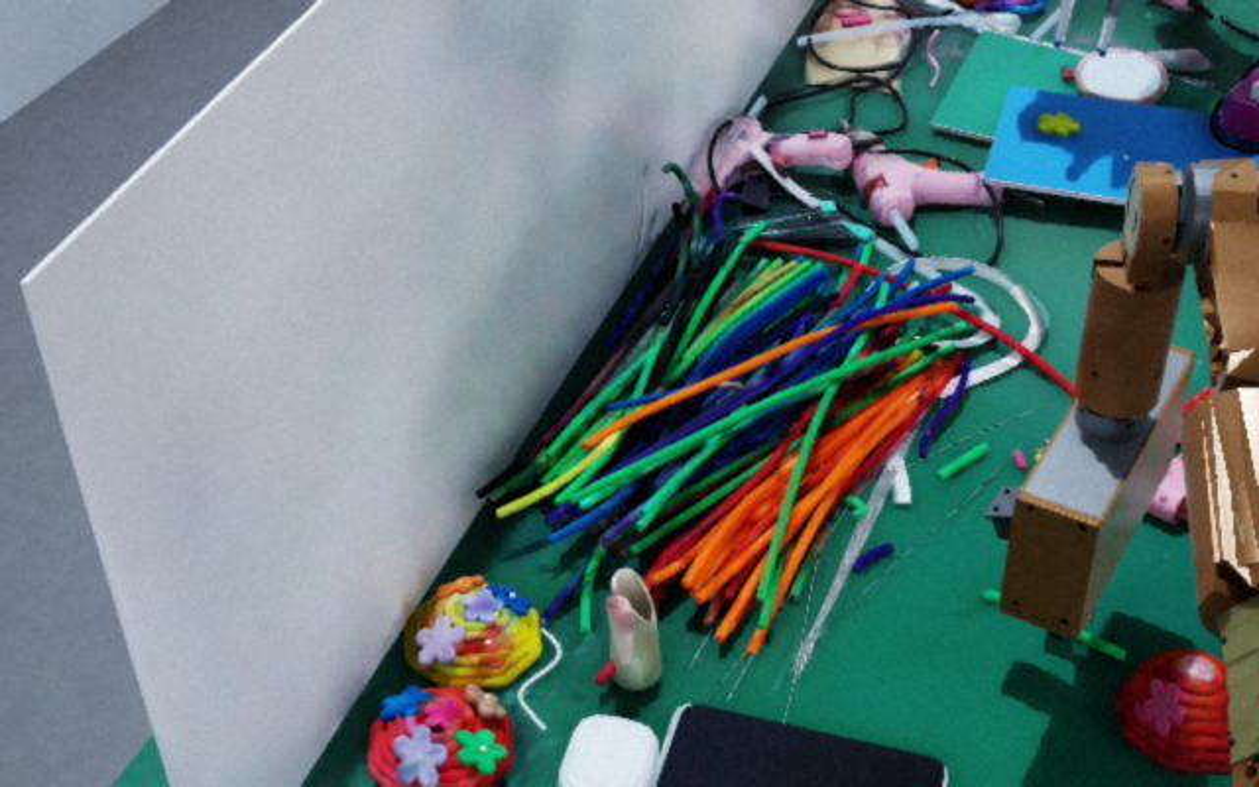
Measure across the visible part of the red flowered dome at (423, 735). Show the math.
Physical size ≈ 7.8 cm
Endpoints: (370, 735), (511, 735)
Size in the image = 511 - 370 = 141 px
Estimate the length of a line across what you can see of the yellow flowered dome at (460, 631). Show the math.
Physical size ≈ 8.0 cm
Endpoints: (405, 631), (540, 631)
Size in the image = 540 - 405 = 135 px
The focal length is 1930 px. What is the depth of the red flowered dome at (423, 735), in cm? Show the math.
Distance = focal length * physical size / size in the image = 1930 * 7.8 / 141 = 106.8 cm
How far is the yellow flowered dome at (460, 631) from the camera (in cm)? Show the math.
Distance = focal length * physical size / size in the image = 1930 * 8.0 / 135 = 114.4 cm
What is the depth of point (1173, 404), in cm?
103.1
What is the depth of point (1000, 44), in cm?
164.7
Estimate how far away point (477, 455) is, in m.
1.202
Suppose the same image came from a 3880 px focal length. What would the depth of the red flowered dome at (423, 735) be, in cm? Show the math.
Distance = focal length * physical size / size in the image = 3880 * 7.8 / 141 = 214.6 cm
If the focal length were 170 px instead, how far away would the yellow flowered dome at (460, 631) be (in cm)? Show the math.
Distance = focal length * physical size / size in the image = 170 * 8.0 / 135 = 10.1 cm
